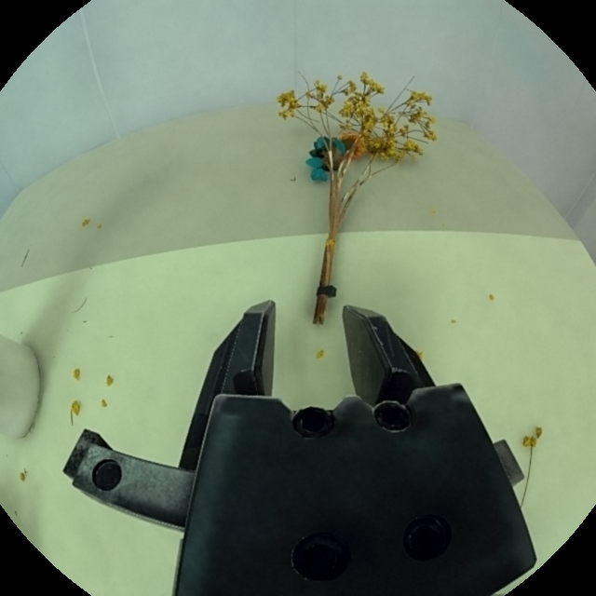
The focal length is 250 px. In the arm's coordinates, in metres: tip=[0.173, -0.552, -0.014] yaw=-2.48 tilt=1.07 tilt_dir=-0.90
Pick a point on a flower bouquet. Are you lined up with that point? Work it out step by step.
Flower bouquet: pixel (323, 152)
Going straight down, the gripper lands at: (306, 338)
Offset right in the picture ≈ 0.021 m
Offset up in the picture ≈ 0.166 m
Picture right, in the arm's axes = (cos(yaw), sin(yaw)) = (cos(-2.48), sin(-2.48)) = (-0.789, -0.614)
Picture up, in the arm's axes = (-sin(yaw), cos(yaw)) = (0.614, -0.789)
Move = offset right · picture right + offset up · picture up = 0.021 · (-0.789, -0.614) + 0.166 · (0.614, -0.789) = (0.085, -0.144) m
New position = tip + move = (0.173, -0.552) + (0.085, -0.144) = (0.258, -0.696) m
Length of the move = √(0.085² + (-0.144)²) = 0.167 m
Lined up (within 0.02 m)? 0.167 ≥ 0.02, so no
